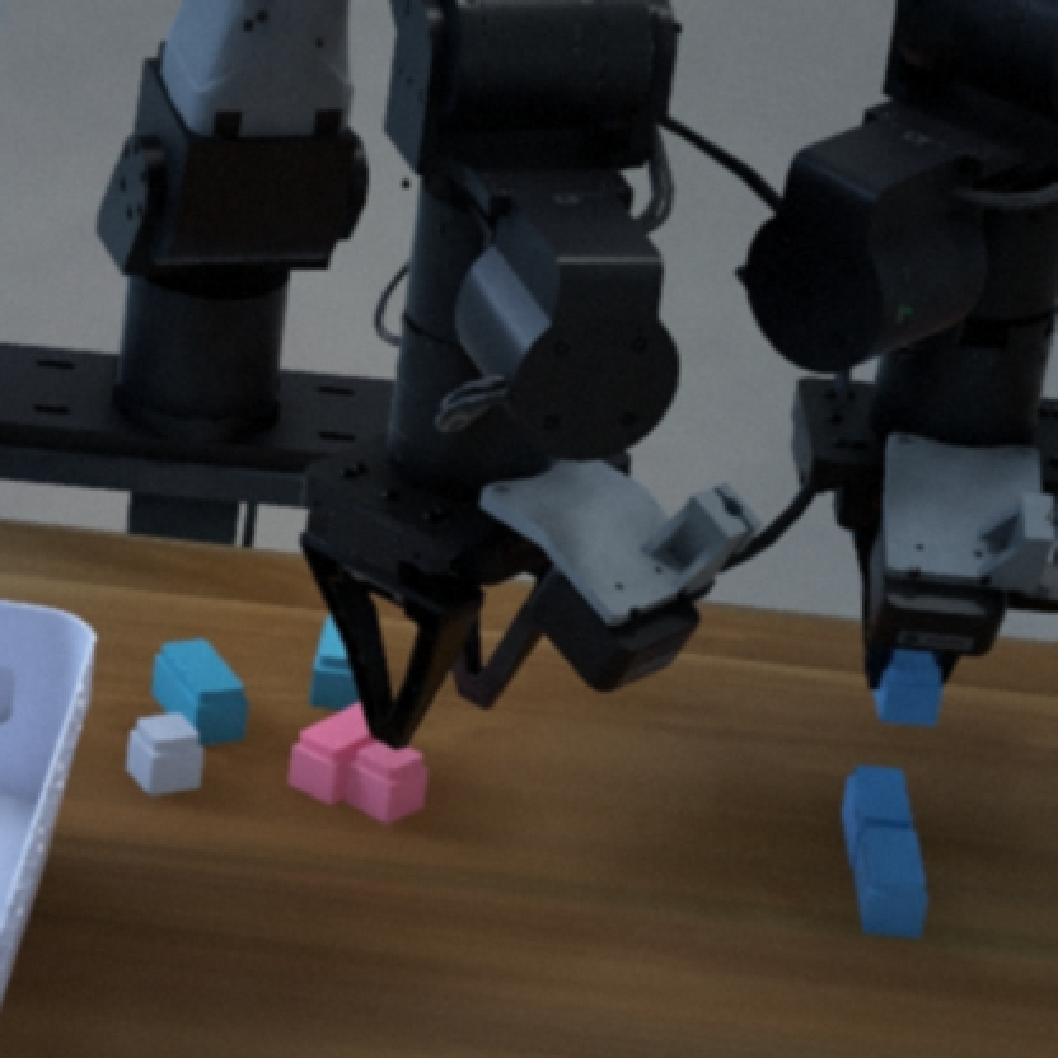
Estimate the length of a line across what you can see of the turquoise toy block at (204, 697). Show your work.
Real size: about 4.4 cm
Endpoints: (162, 648), (239, 739)
Size in pixels = sqrt((239 - 162)^2 + (739 - 648)^2) = 119 px
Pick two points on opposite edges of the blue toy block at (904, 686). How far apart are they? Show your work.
Real size: about 2.2 cm
Endpoints: (880, 684), (943, 690)
Size in pixels = sqrt((943 - 880)^2 + (690 - 684)^2) = 63 px
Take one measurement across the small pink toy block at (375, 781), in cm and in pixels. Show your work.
Real size: about 2.7 cm
Endpoints: (348, 778), (424, 788)
Size in pixels = sqrt((424 - 348)^2 + (788 - 778)^2) = 77 px
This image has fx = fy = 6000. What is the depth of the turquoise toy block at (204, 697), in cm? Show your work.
Depth = focal length * real size / size in pixels = 6000 * 4.4 / 119 = 221.8 cm
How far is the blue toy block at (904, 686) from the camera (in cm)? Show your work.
Depth = focal length * real size / size in pixels = 6000 * 2.2 / 63 = 209.5 cm
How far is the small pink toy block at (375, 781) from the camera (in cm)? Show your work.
Depth = focal length * real size / size in pixels = 6000 * 2.7 / 77 = 210.4 cm
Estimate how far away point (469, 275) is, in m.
1.944
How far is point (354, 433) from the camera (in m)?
2.314
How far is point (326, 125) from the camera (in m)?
2.224
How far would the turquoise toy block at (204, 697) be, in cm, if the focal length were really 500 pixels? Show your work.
Depth = focal length * real size / size in pixels = 500 * 4.4 / 119 = 18.5 cm
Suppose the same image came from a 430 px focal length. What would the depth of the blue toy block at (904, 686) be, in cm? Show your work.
Depth = focal length * real size / size in pixels = 430 * 2.2 / 63 = 15.0 cm
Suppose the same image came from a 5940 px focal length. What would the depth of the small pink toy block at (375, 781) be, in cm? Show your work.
Depth = focal length * real size / size in pixels = 5940 * 2.7 / 77 = 208.3 cm
